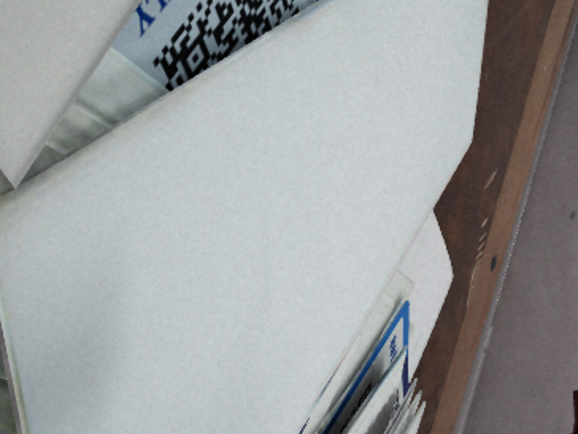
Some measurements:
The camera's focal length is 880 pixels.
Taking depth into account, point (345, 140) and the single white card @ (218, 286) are 2.4 inches apart.
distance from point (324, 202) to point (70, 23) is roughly 3.8 inches
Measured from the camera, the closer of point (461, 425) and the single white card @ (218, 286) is the single white card @ (218, 286).
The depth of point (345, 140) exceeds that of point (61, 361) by 3.3 inches.
